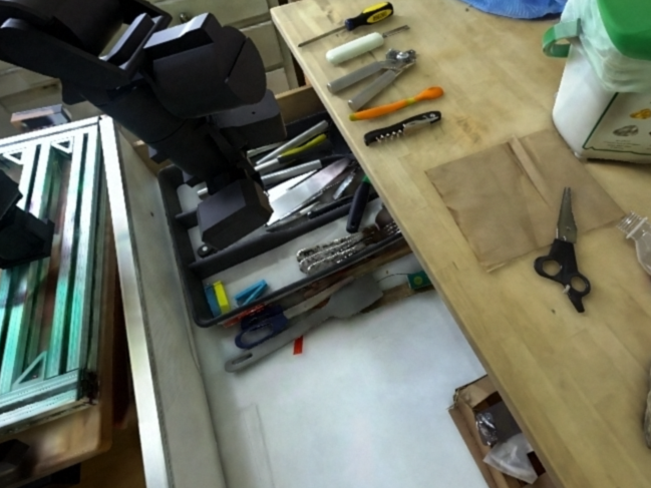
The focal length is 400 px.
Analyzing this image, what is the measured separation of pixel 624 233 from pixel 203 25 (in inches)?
19.92

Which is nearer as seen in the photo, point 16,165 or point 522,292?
point 522,292

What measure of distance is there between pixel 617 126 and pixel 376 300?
42.1 centimetres

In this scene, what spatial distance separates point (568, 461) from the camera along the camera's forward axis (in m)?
0.362

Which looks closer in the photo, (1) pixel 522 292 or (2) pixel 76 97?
(2) pixel 76 97

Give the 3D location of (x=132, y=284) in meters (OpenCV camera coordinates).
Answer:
(-0.237, 0.046, 0.565)

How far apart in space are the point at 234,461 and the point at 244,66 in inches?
20.27

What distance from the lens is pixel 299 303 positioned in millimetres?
685

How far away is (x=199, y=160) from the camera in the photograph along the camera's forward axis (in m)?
0.378

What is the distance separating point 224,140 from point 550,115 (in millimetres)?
484

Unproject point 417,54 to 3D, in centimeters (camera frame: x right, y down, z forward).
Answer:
(16.5, -33.8, 66.2)

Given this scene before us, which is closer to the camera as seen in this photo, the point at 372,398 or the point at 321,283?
the point at 372,398

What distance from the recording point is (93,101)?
0.319 meters

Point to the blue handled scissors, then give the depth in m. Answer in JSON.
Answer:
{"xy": [280, 323], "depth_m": 0.660}

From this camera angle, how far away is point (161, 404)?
50.1 cm

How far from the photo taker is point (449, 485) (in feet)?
1.759

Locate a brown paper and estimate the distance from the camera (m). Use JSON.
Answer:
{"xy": [508, 226], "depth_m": 0.476}

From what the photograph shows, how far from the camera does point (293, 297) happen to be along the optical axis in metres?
0.692

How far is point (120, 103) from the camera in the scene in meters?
0.315
